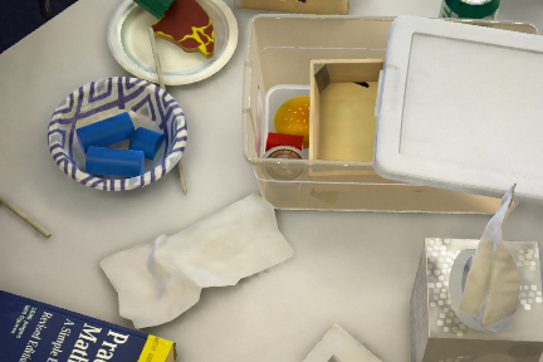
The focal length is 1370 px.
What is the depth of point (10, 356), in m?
1.333
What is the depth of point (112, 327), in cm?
135.6
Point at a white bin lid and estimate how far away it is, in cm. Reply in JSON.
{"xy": [430, 117], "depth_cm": 141.8}
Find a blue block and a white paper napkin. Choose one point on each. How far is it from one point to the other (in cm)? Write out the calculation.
Blue block: pixel (103, 135), depth ≈ 150.2 cm
White paper napkin: pixel (229, 236), depth ≈ 146.8 cm
Offset across the image ≈ 17.9 cm
Depth offset = 150.2 - 146.8 = 3.4 cm
Distance = √(offset across the image² + depth offset²) = √(17.9² + 3.4²) = 18.2 cm
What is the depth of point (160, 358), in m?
1.337
